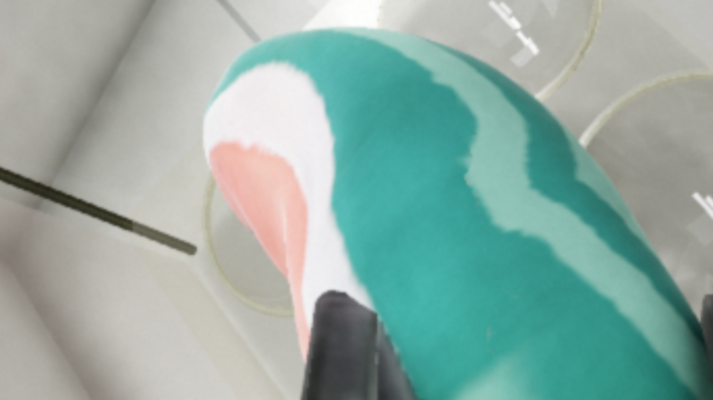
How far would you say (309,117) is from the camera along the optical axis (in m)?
0.171

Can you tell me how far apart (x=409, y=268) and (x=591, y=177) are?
0.028 metres

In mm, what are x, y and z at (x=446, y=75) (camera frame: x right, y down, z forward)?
(11, -15, 169)

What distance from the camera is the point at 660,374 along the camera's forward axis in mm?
143

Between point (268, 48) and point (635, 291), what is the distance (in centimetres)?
6.8

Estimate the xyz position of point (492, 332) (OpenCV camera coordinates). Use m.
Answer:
(0.014, 0.014, 0.143)

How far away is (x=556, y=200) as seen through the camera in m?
0.155

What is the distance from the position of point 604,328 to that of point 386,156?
32 mm

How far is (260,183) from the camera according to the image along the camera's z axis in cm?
18.5

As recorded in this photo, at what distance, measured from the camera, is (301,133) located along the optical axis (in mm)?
173

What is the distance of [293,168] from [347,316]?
0.035m

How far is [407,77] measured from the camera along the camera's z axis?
167 mm

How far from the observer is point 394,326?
0.144 m

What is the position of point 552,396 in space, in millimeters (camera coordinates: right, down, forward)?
(20, 20, 139)

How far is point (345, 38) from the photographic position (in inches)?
7.10

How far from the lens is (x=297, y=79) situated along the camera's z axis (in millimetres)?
178

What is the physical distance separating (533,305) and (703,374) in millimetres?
20

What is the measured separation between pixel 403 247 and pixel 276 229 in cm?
3.8
